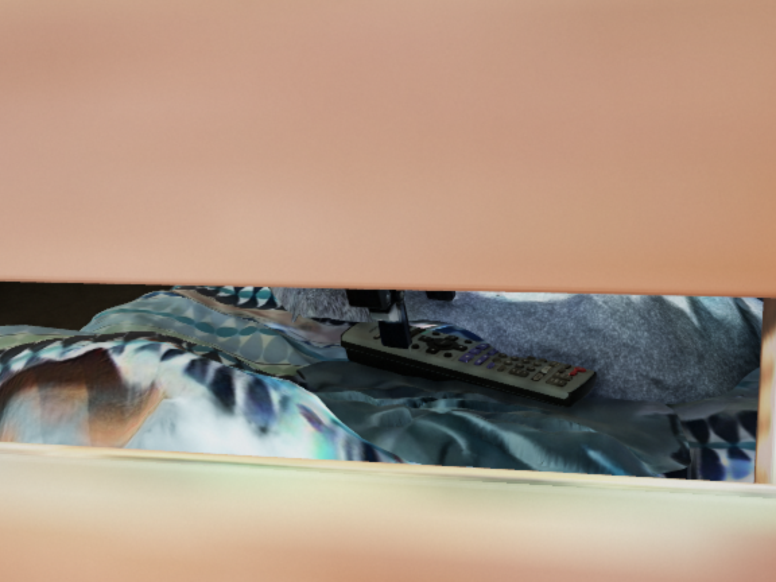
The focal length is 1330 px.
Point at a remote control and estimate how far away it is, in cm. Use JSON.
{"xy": [559, 391], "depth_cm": 92.4}
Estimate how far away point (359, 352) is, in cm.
101.9
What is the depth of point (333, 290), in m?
1.05
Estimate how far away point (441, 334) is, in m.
1.02
